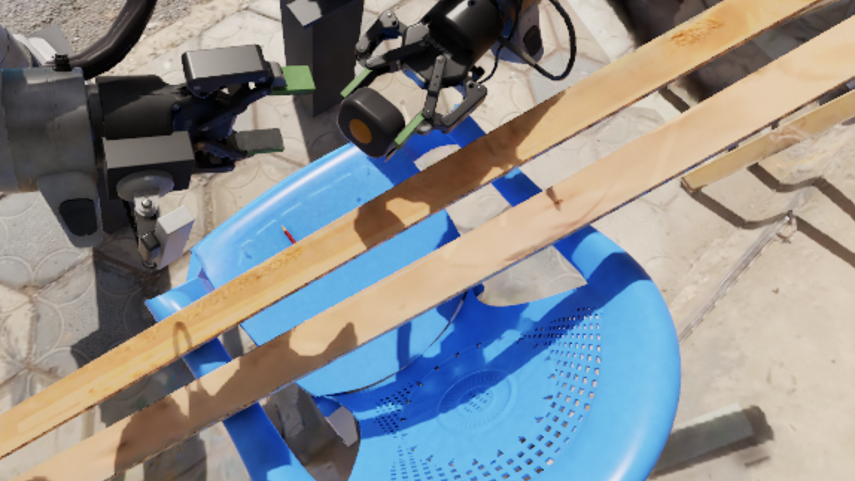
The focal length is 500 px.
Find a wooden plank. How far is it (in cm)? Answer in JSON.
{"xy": [834, 49], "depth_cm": 50.8}
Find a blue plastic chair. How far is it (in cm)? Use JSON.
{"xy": [462, 417], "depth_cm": 62.4}
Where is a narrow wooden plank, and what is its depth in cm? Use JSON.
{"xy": [751, 3], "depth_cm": 59.1}
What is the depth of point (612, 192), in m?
0.54
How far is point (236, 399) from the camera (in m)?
0.59
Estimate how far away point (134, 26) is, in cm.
38.0
